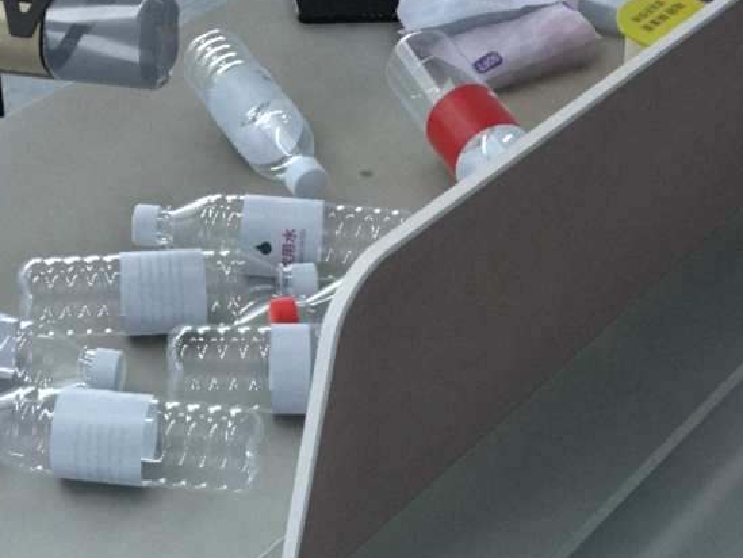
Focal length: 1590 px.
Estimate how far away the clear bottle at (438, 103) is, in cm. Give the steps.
True span ≈ 6.6 cm
Edges: (414, 121), (480, 74)
Apparent span = √((480 - 414)² + (121 - 74)²) = 81 px
Depth = focal length · true span / apparent span = 1590 · 6.6 / 81 = 129.6 cm
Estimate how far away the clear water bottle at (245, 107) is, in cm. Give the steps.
True span ≈ 5.9 cm
Edges: (220, 127), (277, 82)
Apparent span = √((277 - 220)² + (127 - 82)²) = 73 px
Depth = focal length · true span / apparent span = 1590 · 5.9 / 73 = 128.5 cm
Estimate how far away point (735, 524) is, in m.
1.037
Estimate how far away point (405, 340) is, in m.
0.747
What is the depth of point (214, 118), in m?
1.321
